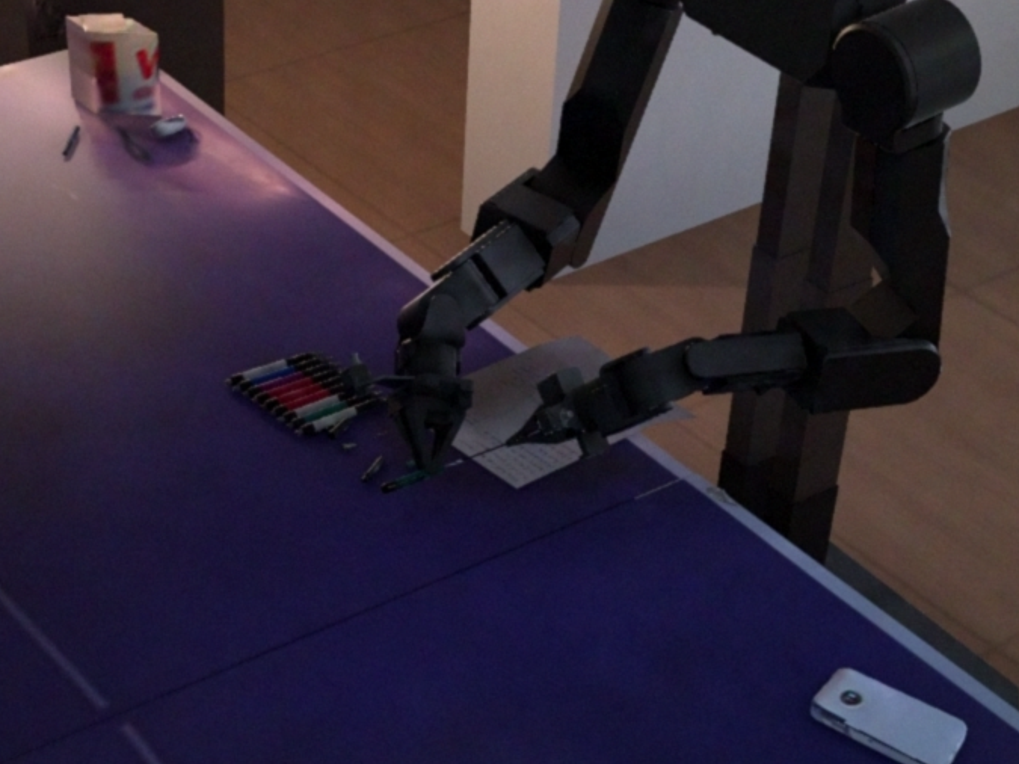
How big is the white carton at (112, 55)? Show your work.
Actual span ≈ 14.3 cm
Opposite edges: (111, 15), (115, 113)
Apparent span = √((115 - 111)² + (113 - 15)²) = 98 px
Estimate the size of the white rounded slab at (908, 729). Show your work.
Actual span ≈ 15.3 cm
Opposite edges: (822, 687), (955, 753)
Apparent span = √((955 - 822)² + (753 - 687)²) = 148 px
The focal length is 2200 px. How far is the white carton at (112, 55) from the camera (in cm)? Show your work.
Distance from the camera = focal length × actual span / apparent span = 2200 × 14.3 / 98 = 321.0 cm
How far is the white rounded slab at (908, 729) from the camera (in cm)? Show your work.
Distance from the camera = focal length × actual span / apparent span = 2200 × 15.3 / 148 = 227.4 cm
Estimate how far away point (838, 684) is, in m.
2.278
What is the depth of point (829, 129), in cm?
264.3
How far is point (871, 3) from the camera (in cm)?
232.4
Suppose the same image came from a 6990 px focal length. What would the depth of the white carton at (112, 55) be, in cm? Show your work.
Distance from the camera = focal length × actual span / apparent span = 6990 × 14.3 / 98 = 1020.0 cm
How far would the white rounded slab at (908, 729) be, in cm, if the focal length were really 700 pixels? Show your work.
Distance from the camera = focal length × actual span / apparent span = 700 × 15.3 / 148 = 72.4 cm
